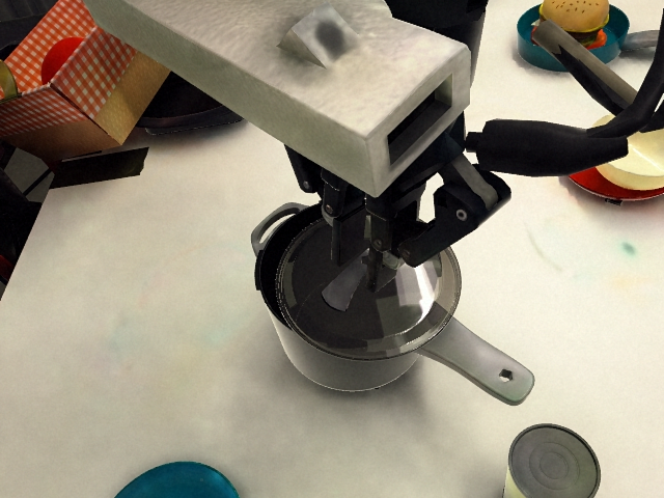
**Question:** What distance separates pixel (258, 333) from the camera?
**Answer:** 43.4 centimetres

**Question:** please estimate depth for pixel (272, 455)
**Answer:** 36.6 centimetres

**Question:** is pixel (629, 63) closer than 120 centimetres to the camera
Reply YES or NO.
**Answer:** YES

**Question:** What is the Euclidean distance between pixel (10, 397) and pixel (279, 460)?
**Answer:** 23.0 centimetres

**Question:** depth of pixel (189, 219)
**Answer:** 53.8 centimetres

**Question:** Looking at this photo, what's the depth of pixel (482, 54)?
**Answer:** 63.9 centimetres

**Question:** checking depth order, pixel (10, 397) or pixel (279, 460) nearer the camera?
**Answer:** pixel (279, 460)

